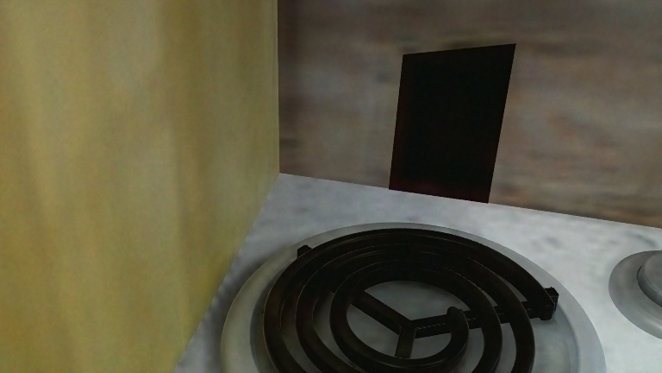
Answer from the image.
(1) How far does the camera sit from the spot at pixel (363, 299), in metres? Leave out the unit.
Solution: 0.290
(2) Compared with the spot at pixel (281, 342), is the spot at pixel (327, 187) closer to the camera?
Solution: No.
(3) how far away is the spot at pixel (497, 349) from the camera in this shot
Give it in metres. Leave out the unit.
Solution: 0.261
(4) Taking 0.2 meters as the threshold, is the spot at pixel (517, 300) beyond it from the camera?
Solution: Yes.
